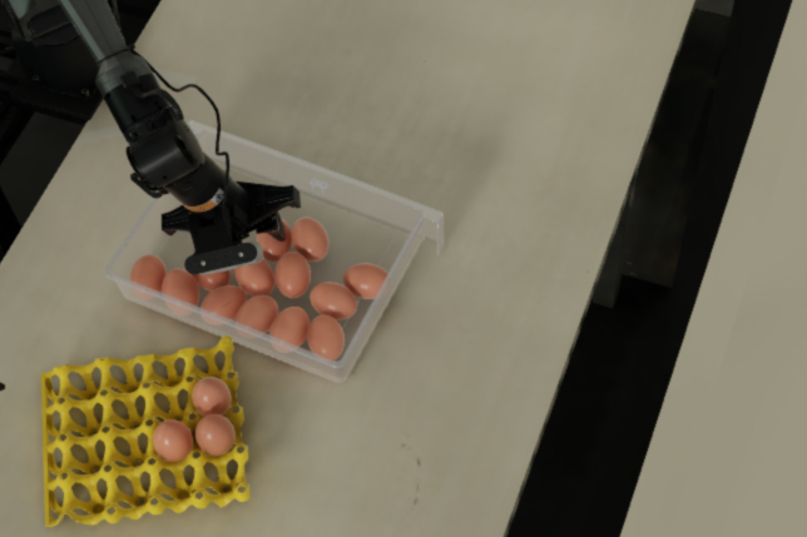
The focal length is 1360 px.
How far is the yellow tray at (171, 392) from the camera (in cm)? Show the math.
Real size ≈ 22.5 cm
Edge pixels: (42, 448), (244, 418)
Size in pixels = √((244 − 42)² + (448 − 418)²) = 204 px
Distance = focal length × real size / size in pixels = 1360 × 22.5 / 204 = 150.0 cm
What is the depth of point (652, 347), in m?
2.49
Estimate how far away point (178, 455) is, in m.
1.49
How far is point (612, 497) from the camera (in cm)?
234.3
